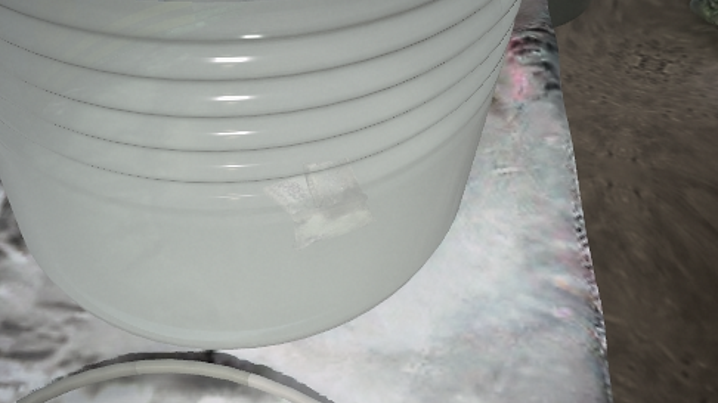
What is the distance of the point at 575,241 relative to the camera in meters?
0.273

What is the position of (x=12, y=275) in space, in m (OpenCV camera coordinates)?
(-0.122, 0.026, 0.260)

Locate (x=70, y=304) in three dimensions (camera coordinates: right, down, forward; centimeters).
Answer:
(-10.0, 3.6, 25.5)

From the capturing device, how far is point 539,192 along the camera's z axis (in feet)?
0.955

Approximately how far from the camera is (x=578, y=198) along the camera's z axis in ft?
0.948

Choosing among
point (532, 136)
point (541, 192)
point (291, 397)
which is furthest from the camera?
point (532, 136)

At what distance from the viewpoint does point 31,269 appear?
0.262 meters

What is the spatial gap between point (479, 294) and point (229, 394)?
0.301ft

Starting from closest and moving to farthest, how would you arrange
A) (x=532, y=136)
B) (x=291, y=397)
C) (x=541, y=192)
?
(x=291, y=397) < (x=541, y=192) < (x=532, y=136)

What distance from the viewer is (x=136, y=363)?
0.762 ft

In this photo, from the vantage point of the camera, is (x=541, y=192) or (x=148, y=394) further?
(x=541, y=192)

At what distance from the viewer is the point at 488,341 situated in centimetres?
24.3

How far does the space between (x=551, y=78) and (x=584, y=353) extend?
14.2 cm

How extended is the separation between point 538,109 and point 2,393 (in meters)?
0.233

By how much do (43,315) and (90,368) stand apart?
0.095 ft

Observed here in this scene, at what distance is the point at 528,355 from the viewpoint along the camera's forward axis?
0.236 meters

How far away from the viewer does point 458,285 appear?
26.1cm

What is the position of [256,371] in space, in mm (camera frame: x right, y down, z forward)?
(-33, 55, 239)

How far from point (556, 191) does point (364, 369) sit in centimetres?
11.0

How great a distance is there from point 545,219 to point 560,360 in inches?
2.56

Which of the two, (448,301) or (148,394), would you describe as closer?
(148,394)

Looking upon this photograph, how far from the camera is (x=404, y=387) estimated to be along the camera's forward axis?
0.765ft

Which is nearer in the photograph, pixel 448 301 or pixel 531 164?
pixel 448 301
